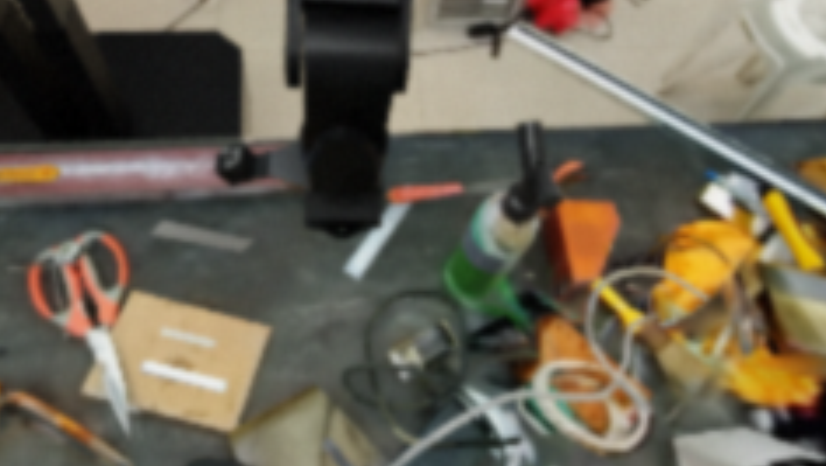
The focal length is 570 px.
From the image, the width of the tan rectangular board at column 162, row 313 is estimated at 0.136 m.
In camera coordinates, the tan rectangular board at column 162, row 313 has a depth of 0.569 m.
